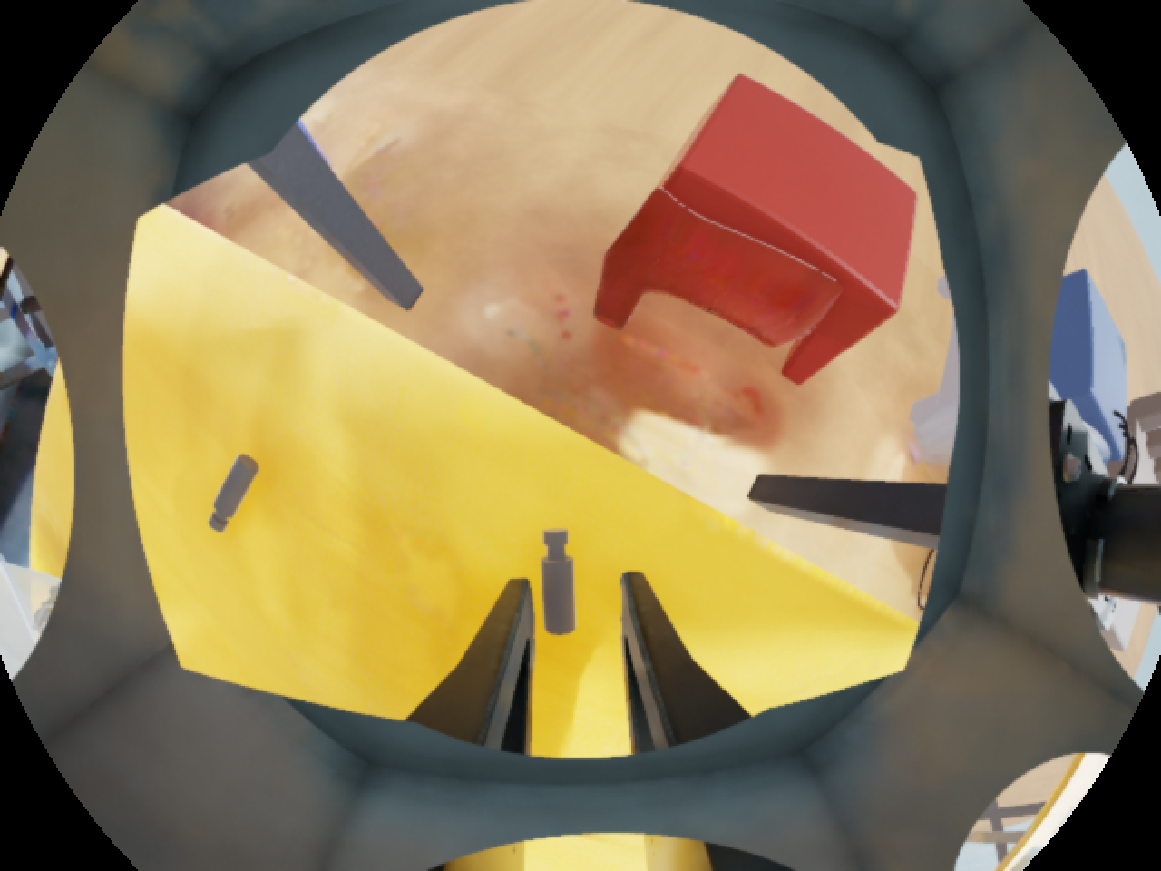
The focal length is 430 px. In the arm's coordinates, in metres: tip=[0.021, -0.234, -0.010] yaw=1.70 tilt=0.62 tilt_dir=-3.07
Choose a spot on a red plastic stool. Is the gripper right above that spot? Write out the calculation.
Red plastic stool: at (748, 175)
Spot straight below the gripper: (575, 580)
Offset right in the picture ≈ 0.199 m
Offset up in the picture ≈ 0.322 m
Picture right, in the arm's axes = (cos(yaw), sin(yaw)) = (cos(1.70), sin(1.70)) = (-0.129, 0.992)
Picture up, in the arm's axes = (-sin(yaw), cos(yaw)) = (-0.992, -0.129)
Move = offset right · picture right + offset up · picture up = 0.199 · (-0.129, 0.992) + 0.322 · (-0.992, -0.129) = (-0.345, 0.156) m
Goal = tip + move = (0.021, -0.234) + (-0.345, 0.156) = (-0.324, -0.078) m
Distance to move = √((-0.345)² + 0.156²) = 0.379 m
Lined up (within 0.02 m)? 0.379 ≥ 0.02, so no
